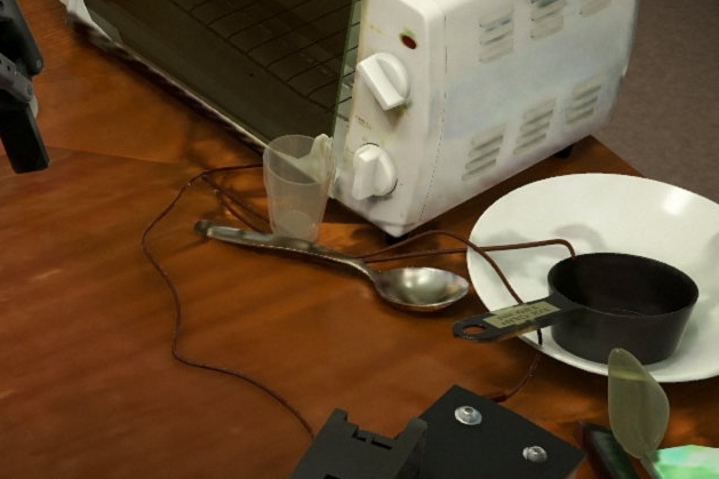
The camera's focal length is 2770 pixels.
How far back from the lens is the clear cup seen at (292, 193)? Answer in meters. 1.9 m.
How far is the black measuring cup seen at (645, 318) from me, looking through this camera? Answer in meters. 1.8 m.
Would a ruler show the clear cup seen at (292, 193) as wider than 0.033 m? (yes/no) Yes.
